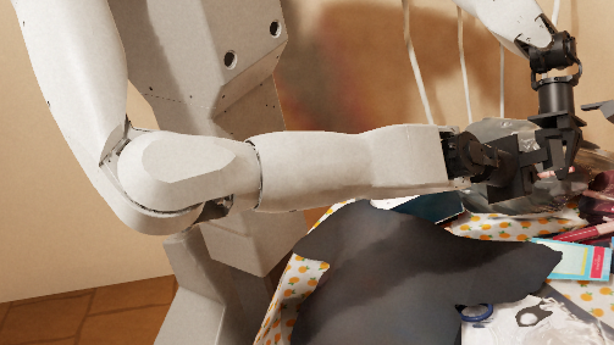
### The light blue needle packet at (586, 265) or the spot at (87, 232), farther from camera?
the spot at (87, 232)

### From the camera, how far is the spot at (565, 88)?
about 1.140 meters

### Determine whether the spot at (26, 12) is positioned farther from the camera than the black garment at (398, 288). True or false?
false

